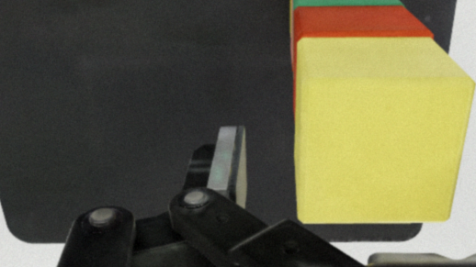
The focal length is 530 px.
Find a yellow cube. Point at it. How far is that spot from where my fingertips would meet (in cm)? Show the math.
Where the fingertips would meet: at (381, 133), depth ~ 16.7 cm
Yellow cube: at (407, 129), depth ~ 15.5 cm
Forward = object depth - fingertip depth = 15.5 - 16.7 = -1.2 cm
Right of the fingertips ~ 0.5 cm
Down from the fingertips ~ 0.0 cm
Straight-line distance = sqrt(forward**2 + right**2 + down**2) = sqrt((-1.2)**2 + 0.5**2 + 0.0**2) = 1.3 cm
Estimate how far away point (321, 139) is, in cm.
15.6
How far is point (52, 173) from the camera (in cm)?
44.5
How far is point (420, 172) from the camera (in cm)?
16.2
